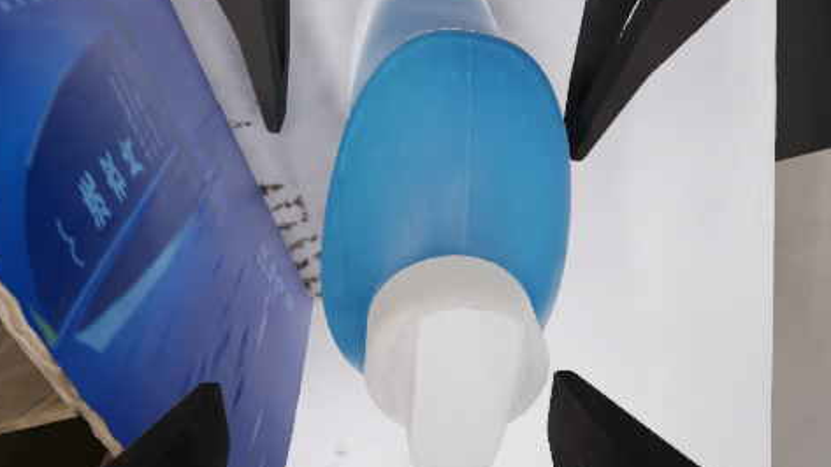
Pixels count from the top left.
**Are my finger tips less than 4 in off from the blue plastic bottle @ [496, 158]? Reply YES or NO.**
YES

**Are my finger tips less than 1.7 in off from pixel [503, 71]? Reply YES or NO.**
NO

